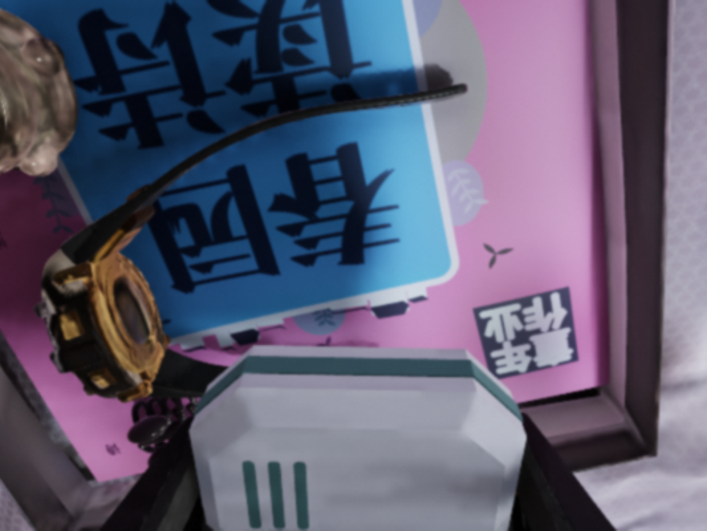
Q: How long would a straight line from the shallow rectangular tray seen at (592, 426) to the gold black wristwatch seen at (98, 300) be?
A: Around 176 mm.
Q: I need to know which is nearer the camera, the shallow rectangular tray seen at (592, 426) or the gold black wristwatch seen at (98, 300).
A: Should be the gold black wristwatch.
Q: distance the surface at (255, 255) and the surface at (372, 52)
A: roughly 75 mm
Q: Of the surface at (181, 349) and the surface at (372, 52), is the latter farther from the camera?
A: nope
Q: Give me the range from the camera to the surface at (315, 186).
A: 167 mm, roughly.
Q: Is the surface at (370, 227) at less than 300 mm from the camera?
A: yep
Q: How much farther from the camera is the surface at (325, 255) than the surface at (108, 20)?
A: My estimate is 32 mm.
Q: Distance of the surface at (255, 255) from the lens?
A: Estimated at 178 mm.
